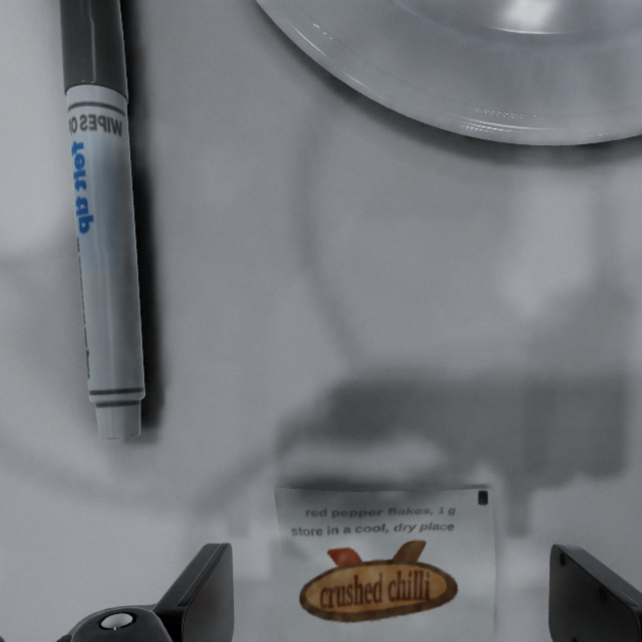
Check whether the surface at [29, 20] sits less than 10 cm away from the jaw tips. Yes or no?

no

